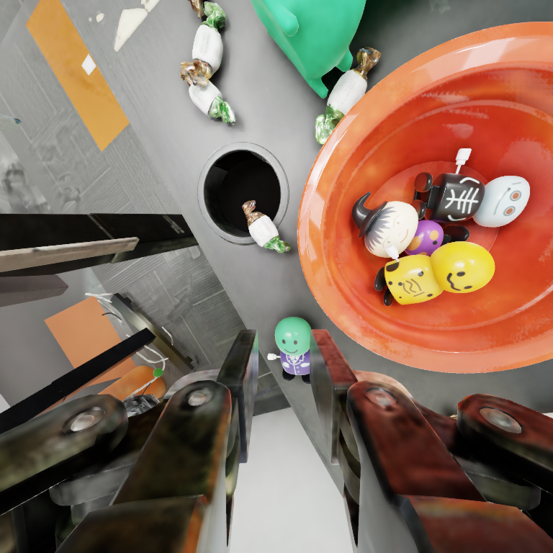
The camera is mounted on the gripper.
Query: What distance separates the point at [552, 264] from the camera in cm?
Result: 12.8 cm.
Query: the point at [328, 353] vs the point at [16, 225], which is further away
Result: The point at [16, 225].
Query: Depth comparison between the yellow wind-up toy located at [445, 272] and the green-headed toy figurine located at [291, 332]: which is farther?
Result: The green-headed toy figurine.
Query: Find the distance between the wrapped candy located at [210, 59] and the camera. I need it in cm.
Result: 16.0 cm.
